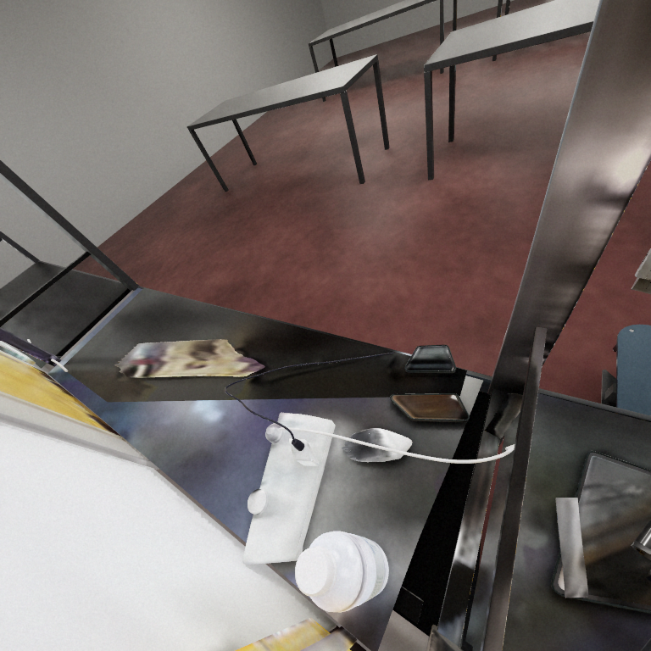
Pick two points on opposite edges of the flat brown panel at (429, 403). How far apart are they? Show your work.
Real size: about 5.0 cm
Edges: (429, 421), (430, 393)
Size in the image = sqrt((430 - 429)^2 + (421 - 393)^2) = 28 px
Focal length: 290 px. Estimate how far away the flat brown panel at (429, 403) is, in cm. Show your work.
Depth = focal length * real size / size in the image = 290 * 5.0 / 28 = 51.8 cm
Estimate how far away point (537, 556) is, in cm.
36.8
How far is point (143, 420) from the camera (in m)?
0.72
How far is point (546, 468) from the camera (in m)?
0.42
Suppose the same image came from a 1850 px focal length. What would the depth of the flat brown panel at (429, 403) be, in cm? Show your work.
Depth = focal length * real size / size in the image = 1850 * 5.0 / 28 = 330.4 cm
